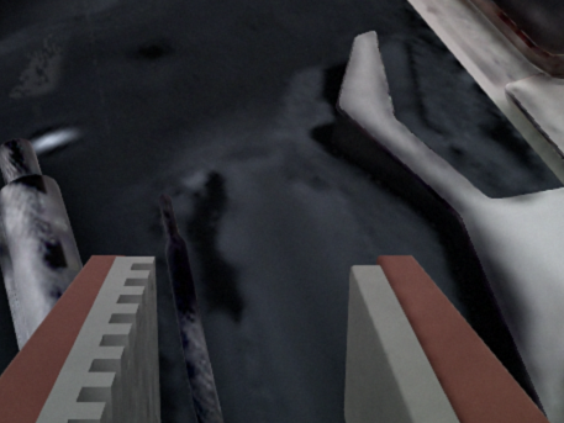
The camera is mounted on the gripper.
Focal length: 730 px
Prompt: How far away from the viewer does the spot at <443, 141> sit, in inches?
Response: 5.5

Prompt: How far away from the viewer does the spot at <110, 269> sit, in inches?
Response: 2.8

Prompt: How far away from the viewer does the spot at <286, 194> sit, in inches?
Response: 5.1

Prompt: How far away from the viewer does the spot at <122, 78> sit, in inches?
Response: 5.6

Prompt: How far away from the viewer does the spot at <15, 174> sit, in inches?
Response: 4.5

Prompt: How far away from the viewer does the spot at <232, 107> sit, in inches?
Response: 5.5

